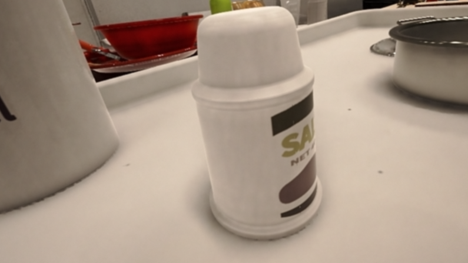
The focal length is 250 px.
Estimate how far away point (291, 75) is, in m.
0.07
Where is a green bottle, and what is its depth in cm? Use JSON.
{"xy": [215, 1], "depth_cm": 45.9}
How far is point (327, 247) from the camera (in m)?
0.08
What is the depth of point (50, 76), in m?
0.11
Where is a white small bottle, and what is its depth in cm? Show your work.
Position in the image: (258, 181)
Edges: (243, 9), (272, 238)
Size in pixels = √((272 - 243)² + (238 - 9)²) = 231 px
Physical size ≈ 7.1 cm
Distance from the camera = focal length × physical size / size in pixels = 250 × 7.1 / 231 = 7.7 cm
